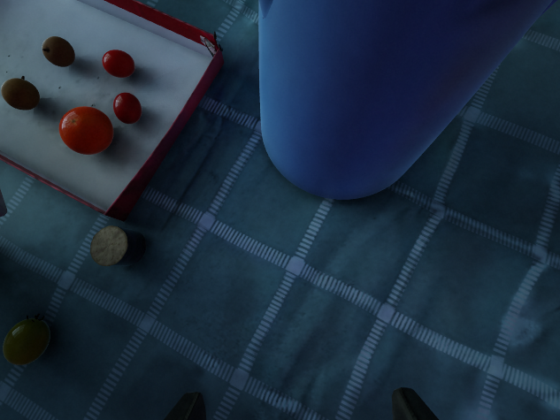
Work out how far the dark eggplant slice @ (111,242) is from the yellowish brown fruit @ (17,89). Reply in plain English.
Measured in 3D, the distance from the dark eggplant slice @ (111,242) to the yellowish brown fruit @ (17,89) is 176 millimeters.
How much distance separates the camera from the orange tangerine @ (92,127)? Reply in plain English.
The range from the camera to the orange tangerine @ (92,127) is 268 millimeters.
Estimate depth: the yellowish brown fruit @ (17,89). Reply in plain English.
Measured from the camera, the yellowish brown fruit @ (17,89) is 284 millimeters away.
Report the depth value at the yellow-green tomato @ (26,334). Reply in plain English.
Relative to the camera, the yellow-green tomato @ (26,334) sits at a depth of 246 millimeters.
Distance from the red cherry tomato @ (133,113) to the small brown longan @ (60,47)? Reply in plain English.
Measured in 3D, the distance from the small brown longan @ (60,47) to the red cherry tomato @ (133,113) is 100 millimeters.
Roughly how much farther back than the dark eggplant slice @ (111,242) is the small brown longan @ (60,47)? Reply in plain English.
Taking the dark eggplant slice @ (111,242) as the reference, the small brown longan @ (60,47) is farther away by 44 millimeters.
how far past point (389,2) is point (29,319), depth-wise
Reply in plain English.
Point (29,319) is more remote from the camera than point (389,2) by 159 millimeters.
